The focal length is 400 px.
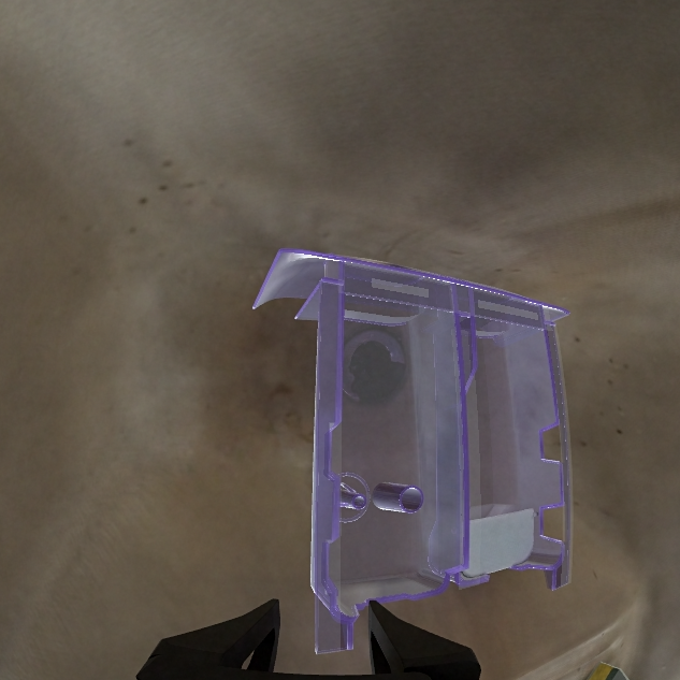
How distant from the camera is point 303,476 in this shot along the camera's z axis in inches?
11.42

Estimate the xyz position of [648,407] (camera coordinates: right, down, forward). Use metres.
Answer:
(0.266, 0.060, 0.268)

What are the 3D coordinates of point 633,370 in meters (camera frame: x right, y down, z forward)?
(0.258, 0.027, 0.283)

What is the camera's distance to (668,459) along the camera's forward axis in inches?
9.64

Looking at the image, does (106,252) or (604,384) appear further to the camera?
(604,384)

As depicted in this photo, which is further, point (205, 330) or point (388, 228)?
point (205, 330)

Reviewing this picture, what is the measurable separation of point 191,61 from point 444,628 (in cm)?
30.5

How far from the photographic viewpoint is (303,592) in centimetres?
20.3

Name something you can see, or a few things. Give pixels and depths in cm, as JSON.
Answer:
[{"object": "purple plastic container", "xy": [399, 445], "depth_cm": 24.7}]

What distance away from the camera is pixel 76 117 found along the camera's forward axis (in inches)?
3.98

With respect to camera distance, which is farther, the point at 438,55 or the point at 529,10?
the point at 438,55

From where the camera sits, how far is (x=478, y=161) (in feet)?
0.445

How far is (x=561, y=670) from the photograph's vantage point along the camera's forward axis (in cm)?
18.9

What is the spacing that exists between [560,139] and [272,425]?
265mm

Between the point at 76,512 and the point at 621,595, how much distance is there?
42.1cm

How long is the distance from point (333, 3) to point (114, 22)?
0.196ft

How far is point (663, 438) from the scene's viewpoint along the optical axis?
0.252 metres

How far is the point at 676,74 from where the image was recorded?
0.059m
